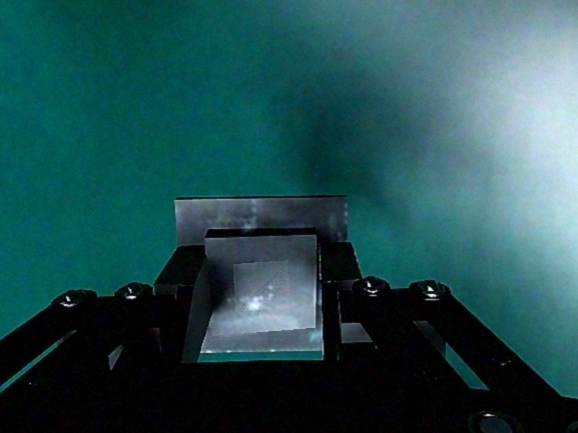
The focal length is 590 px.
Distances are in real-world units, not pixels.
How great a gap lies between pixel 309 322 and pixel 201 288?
0.03m

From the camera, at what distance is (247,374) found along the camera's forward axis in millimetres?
78

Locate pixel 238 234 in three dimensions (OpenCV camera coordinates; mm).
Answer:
(-11, 4, 129)

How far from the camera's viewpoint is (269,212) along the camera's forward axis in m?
0.13

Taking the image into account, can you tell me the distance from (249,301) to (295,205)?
2.4cm

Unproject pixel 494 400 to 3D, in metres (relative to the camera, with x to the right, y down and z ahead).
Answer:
(0.024, 0.021, 0.070)

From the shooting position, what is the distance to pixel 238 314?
0.14m

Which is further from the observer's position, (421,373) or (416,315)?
(416,315)

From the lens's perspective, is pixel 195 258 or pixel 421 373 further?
pixel 195 258

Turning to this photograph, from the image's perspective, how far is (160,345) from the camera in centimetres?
10.3

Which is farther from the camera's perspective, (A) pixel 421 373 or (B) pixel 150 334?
(B) pixel 150 334

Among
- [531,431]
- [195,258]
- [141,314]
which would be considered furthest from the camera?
[195,258]

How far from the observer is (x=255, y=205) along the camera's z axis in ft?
0.43

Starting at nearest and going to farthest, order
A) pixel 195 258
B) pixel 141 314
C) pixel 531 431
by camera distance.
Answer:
1. pixel 531 431
2. pixel 141 314
3. pixel 195 258

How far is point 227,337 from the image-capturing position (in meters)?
0.14

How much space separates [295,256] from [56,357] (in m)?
0.06

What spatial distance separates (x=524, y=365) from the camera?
8.1 cm

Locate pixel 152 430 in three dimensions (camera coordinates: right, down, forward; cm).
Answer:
(-1.5, 2.4, 6.9)

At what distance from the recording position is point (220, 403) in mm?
73

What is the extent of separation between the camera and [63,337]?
0.10 m

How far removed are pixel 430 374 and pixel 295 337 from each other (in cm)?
6.4

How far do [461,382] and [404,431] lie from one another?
0.052 ft
